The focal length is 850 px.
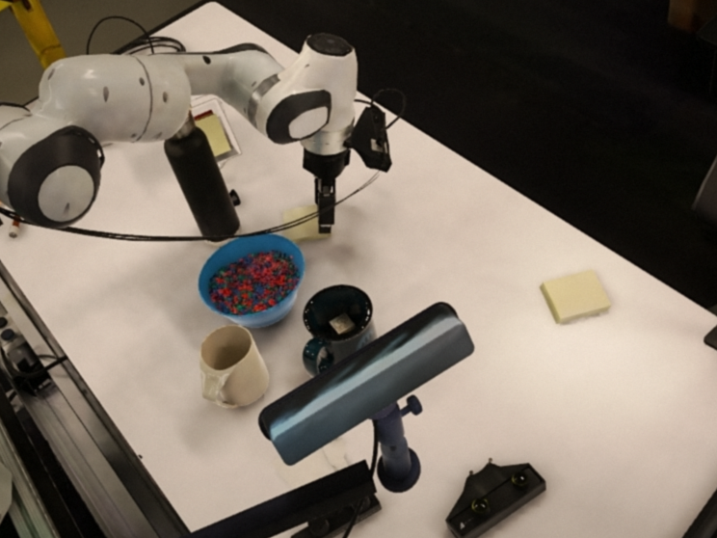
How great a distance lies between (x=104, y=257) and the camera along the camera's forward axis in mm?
1548

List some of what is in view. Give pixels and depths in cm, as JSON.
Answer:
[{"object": "black water bottle", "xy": [197, 164], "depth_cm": 137.2}, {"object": "beige mug", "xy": [223, 363], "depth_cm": 130.0}]

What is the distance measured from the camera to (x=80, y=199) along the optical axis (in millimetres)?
955

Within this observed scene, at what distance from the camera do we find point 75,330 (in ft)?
4.729

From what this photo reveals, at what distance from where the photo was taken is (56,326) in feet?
4.774

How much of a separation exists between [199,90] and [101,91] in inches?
10.14

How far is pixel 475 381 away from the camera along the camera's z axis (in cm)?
124.0

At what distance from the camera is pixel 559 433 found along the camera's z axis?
1.164 metres

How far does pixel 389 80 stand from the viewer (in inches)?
119.63

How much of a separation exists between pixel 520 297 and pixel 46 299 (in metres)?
0.825

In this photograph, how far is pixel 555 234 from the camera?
4.585 ft

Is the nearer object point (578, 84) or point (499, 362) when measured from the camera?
point (499, 362)

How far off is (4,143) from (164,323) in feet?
1.727

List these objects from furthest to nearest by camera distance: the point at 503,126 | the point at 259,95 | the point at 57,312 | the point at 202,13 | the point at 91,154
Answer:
1. the point at 503,126
2. the point at 202,13
3. the point at 57,312
4. the point at 259,95
5. the point at 91,154

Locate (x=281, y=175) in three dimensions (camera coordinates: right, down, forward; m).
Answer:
(-0.145, -0.176, 1.611)

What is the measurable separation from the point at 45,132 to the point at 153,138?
0.153 metres

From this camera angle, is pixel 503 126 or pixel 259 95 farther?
pixel 503 126

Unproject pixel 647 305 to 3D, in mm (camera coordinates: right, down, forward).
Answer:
(424, 53, 1277)
